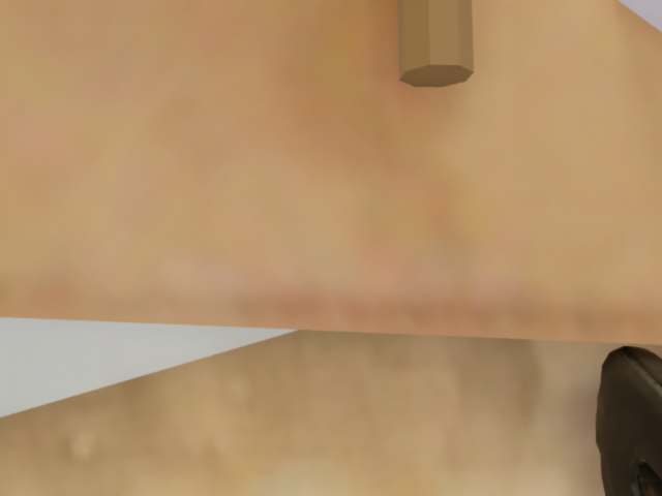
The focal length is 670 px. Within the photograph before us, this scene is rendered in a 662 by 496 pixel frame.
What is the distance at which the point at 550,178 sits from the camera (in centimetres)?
8.8

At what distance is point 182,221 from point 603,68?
59 millimetres

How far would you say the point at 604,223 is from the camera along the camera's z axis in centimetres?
8.9

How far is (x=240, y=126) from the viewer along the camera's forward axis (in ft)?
0.279

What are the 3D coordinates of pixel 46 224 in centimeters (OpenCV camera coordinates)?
(-3.5, -0.3, 8.2)

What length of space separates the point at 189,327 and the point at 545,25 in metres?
0.067

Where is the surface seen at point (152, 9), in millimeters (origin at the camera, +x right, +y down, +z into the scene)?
(-22, -30, 85)

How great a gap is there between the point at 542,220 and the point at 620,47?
0.026 meters

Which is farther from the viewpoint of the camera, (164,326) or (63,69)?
(164,326)

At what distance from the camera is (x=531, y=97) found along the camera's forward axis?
3.50 inches

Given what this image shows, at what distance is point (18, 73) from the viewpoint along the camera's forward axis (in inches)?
3.26

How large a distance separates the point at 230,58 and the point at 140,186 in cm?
2.0

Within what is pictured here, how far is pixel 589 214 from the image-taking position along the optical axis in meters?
0.089

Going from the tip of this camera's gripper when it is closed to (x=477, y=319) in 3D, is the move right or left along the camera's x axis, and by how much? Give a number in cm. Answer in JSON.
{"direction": "right", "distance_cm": 2.6}

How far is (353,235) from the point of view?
0.280 feet

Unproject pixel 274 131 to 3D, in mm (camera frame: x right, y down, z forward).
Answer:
(-7, -15, 85)

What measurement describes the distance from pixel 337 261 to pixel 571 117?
0.037 metres

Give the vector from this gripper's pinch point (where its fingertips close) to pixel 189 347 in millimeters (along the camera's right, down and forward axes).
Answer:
(-14, -4, 7)

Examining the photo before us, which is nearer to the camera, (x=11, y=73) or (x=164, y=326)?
(x=11, y=73)

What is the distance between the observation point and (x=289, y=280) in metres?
0.084

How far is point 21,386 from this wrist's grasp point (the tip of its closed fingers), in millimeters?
40

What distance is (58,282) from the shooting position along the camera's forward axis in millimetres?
82

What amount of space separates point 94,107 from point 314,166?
0.092ft

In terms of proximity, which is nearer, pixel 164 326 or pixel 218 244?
pixel 218 244
